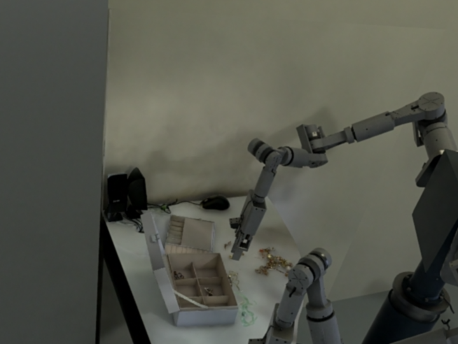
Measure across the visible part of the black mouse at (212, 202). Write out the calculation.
Real size ~ 10.7 cm
Endpoints: (200, 202), (229, 202)
Size in pixels = 229 - 200 = 29 px
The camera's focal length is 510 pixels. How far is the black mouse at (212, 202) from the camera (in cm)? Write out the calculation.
Depth = focal length * real size / size in pixels = 510 * 10.7 / 29 = 188.2 cm
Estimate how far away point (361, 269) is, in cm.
257.0
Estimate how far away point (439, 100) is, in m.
1.475
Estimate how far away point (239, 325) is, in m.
1.414
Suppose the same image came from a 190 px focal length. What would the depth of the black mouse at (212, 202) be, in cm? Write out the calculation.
Depth = focal length * real size / size in pixels = 190 * 10.7 / 29 = 70.1 cm
